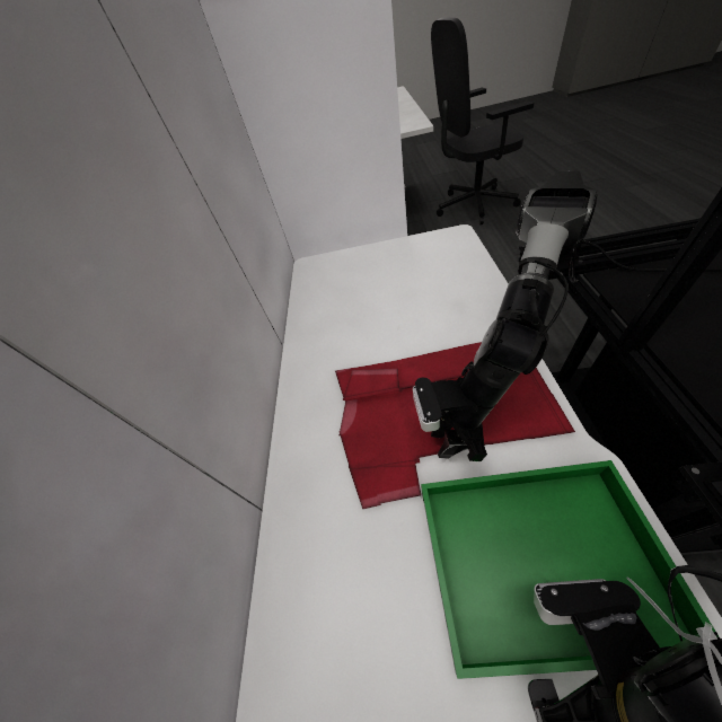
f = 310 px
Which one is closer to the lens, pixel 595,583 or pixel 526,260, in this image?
pixel 595,583
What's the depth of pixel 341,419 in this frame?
approx. 629 mm
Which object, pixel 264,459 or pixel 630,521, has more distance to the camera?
pixel 264,459
